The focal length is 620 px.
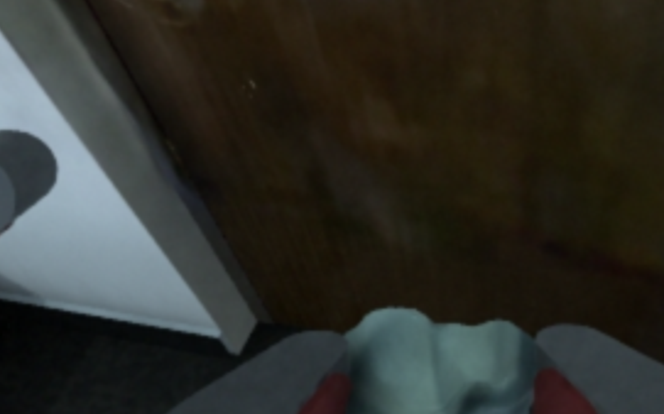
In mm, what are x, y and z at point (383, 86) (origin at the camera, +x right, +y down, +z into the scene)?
(57, -129, 656)

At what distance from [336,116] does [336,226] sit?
23.8cm

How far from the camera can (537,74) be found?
1.888 feet

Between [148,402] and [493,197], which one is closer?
[493,197]

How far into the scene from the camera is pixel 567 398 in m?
0.14

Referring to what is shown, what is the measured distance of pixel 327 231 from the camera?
934 mm

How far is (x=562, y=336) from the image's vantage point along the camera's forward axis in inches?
6.22

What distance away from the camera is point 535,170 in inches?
27.02

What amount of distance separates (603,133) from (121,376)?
1.04 m

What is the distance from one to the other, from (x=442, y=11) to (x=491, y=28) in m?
0.05

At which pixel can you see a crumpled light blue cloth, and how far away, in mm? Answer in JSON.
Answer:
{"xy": [444, 393], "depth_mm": 147}

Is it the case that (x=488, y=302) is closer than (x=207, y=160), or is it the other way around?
(x=207, y=160)

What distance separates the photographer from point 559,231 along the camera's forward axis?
764mm

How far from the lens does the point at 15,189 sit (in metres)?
0.14

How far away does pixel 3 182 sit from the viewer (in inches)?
5.27

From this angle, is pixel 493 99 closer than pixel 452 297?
Yes

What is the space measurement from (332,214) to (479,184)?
23.7 cm

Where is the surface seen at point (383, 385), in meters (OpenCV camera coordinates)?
(0.013, 0.044, 0.154)
